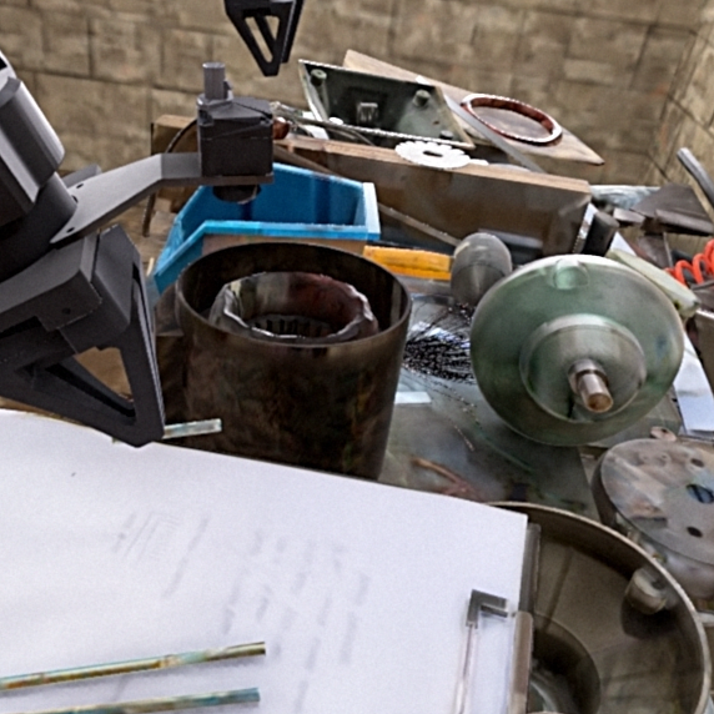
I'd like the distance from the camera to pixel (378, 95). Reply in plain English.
The z-distance from the camera to pixel (378, 95) is 1053 millimetres.
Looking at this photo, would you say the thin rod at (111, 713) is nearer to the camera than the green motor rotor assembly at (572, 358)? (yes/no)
yes
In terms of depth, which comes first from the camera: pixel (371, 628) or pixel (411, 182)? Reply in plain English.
Pixel (371, 628) and pixel (411, 182) differ in depth, and the closer of them is pixel (371, 628).
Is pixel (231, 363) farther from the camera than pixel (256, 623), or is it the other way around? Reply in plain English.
As for pixel (231, 363) and pixel (256, 623), the farther away is pixel (231, 363).
